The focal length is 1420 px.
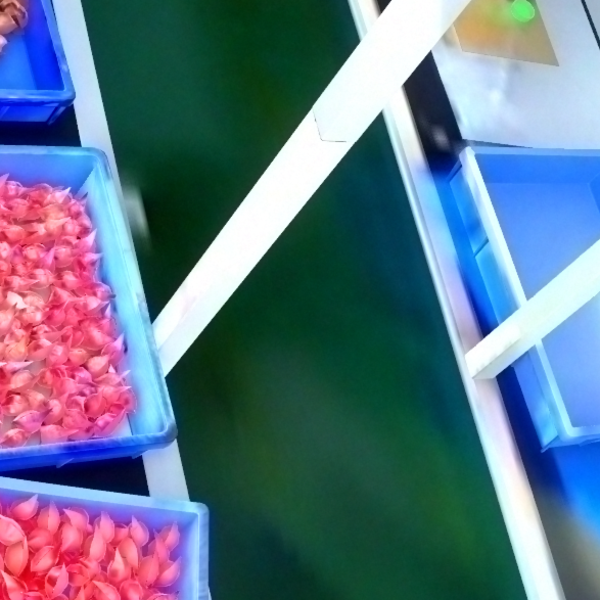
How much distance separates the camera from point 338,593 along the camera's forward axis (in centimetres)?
162.8

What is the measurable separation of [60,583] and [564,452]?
732 mm

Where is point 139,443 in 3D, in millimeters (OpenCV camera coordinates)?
(-169, 151, 1501)

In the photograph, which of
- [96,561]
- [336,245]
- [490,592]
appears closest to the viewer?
[96,561]

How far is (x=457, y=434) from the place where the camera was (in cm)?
181.0

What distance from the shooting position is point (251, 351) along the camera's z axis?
68.37 inches

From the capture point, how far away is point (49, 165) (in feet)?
5.389

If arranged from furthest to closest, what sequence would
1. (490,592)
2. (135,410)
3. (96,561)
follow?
(490,592) → (135,410) → (96,561)

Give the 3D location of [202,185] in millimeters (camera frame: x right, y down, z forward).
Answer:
(-124, -147, 1826)

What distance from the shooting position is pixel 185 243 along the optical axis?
177.1cm

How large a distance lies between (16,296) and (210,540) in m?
0.345

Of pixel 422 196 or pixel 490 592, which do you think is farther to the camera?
pixel 422 196

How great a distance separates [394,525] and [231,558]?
0.725ft

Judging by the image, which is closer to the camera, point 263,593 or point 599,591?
point 263,593

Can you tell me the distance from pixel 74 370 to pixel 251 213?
1.090 feet

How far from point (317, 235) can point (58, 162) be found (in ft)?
1.252

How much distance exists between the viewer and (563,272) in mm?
1665

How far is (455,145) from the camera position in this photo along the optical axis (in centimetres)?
202.5

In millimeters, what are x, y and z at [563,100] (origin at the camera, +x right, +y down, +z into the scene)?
(407, -308, 2173)

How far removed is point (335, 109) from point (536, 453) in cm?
76.5

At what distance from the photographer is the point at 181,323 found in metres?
1.509

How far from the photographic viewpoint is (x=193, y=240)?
177.8 cm

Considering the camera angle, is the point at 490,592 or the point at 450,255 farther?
the point at 450,255
